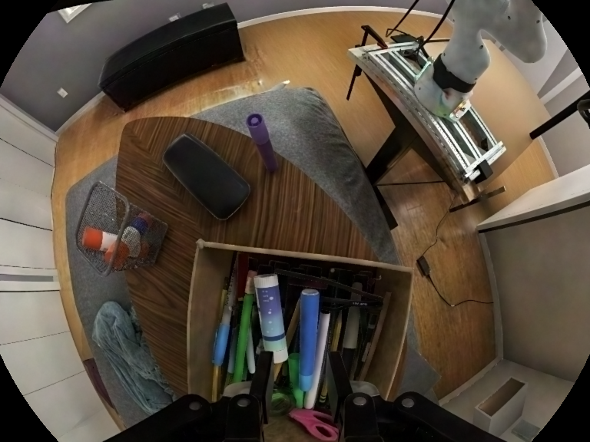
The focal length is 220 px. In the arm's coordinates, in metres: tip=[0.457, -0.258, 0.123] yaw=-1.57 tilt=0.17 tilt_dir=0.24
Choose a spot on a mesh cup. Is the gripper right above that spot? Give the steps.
Mesh cup: at (163, 231)
Where the gripper would land: (301, 319)
Error right in the image ≈ -0.209 m
Error up in the image ≈ 0.094 m
Image right, in the arm's axes = (cos(yaw), sin(yaw)) = (cos(-1.57), sin(-1.57)) = (0.001, -1.000)
Image up, in the arm's axes = (-sin(yaw), cos(yaw)) = (1.000, 0.001)
Move = error right × image right + error up × image up = -0.209 × (0.001, -1.000) + 0.094 × (1.000, 0.001) = (0.094, 0.209) m
Target = tip + move = (0.457, -0.258) + (0.094, 0.209) = (0.551, -0.049) m
Distance to move = √(0.094² + 0.209²) = 0.229 m
Lined up (within 0.02 m)? 0.229 ≥ 0.02, so no
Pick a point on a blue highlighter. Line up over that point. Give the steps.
Blue highlighter: at (306, 357)
Where the gripper would land: (301, 319)
Error right in the image ≈ 0.005 m
Error up in the image ≈ -0.044 m
Image right, in the arm's axes = (cos(yaw), sin(yaw)) = (cos(-1.57), sin(-1.57)) = (0.001, -1.000)
Image up, in the arm's axes = (-sin(yaw), cos(yaw)) = (1.000, 0.001)
Move = error right × image right + error up × image up = 0.005 × (0.001, -1.000) + (-0.044) × (1.000, 0.001) = (-0.044, -0.005) m
Target = tip + move = (0.457, -0.258) + (-0.044, -0.005) = (0.413, -0.263) m
Distance to move = √((-0.044)² + (-0.005)²) = 0.044 m
Lined up to begin with (within 0.02 m)? 0.044 ≥ 0.02, so no
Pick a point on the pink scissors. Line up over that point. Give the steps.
Pink scissors: at (311, 425)
Where the gripper would land: (301, 319)
Error right in the image ≈ 0.014 m
Error up in the image ≈ -0.150 m
Image right, in the arm's axes = (cos(yaw), sin(yaw)) = (cos(-1.57), sin(-1.57)) = (0.001, -1.000)
Image up, in the arm's axes = (-sin(yaw), cos(yaw)) = (1.000, 0.001)
Move = error right × image right + error up × image up = 0.014 × (0.001, -1.000) + (-0.150) × (1.000, 0.001) = (-0.150, -0.014) m
Target = tip + move = (0.457, -0.258) + (-0.150, -0.014) = (0.307, -0.272) m
Distance to move = √((-0.150)² + (-0.014)²) = 0.151 m
Lined up to begin with (within 0.02 m)? 0.151 ≥ 0.02, so no
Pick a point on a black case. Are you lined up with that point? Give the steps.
Black case: at (203, 184)
Where the gripper would land: (301, 319)
Error right in the image ≈ -0.126 m
Error up in the image ≈ 0.152 m
Image right, in the arm's axes = (cos(yaw), sin(yaw)) = (cos(-1.57), sin(-1.57)) = (0.001, -1.000)
Image up, in the arm's axes = (-sin(yaw), cos(yaw)) = (1.000, 0.001)
Move = error right × image right + error up × image up = -0.126 × (0.001, -1.000) + 0.152 × (1.000, 0.001) = (0.152, 0.126) m
Target = tip + move = (0.457, -0.258) + (0.152, 0.126) = (0.609, -0.132) m
Distance to move = √(0.152² + 0.126²) = 0.197 m
Lined up (within 0.02 m)? 0.197 ≥ 0.02, so no
